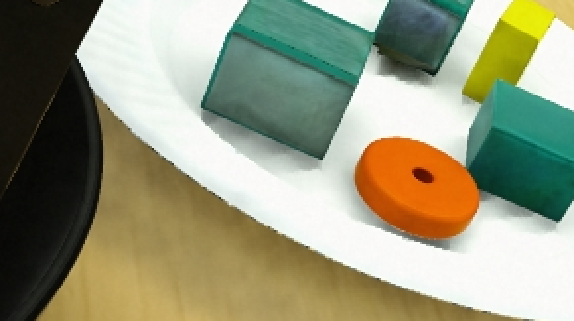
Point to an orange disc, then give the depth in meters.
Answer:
(403, 195), 0.313 meters

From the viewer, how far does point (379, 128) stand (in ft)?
1.167

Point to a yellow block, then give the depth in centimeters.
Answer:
(525, 34), 37.1 centimeters

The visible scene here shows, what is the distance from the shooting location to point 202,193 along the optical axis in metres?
0.303

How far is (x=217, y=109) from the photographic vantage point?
1.073ft

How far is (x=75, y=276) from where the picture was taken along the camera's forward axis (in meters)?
0.264

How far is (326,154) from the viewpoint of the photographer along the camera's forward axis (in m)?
0.334

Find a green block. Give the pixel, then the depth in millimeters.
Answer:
[263, 83], 319 millimeters

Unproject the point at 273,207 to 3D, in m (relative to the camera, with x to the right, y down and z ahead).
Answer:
(-0.003, 0.011, 0.274)

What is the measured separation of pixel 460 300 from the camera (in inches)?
10.43

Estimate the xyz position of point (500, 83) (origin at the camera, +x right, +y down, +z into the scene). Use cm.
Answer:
(6.8, -2.5, 35.6)

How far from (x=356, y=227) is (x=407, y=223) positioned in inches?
1.25

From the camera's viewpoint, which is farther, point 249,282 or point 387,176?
point 387,176

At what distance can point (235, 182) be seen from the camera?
277 mm

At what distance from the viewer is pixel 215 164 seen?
283 millimetres

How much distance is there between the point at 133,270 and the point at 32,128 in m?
0.112

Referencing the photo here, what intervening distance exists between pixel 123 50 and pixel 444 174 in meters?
0.098

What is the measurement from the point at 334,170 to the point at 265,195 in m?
0.056

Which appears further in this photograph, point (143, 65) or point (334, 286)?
point (143, 65)

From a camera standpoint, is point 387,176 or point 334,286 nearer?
point 334,286
